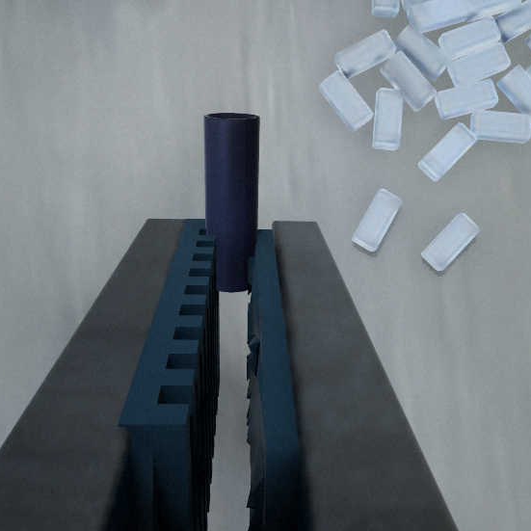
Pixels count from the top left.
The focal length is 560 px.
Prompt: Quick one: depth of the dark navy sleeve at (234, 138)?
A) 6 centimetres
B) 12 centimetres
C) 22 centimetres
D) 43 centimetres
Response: A)

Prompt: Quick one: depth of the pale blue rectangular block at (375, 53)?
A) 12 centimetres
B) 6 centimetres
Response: A)

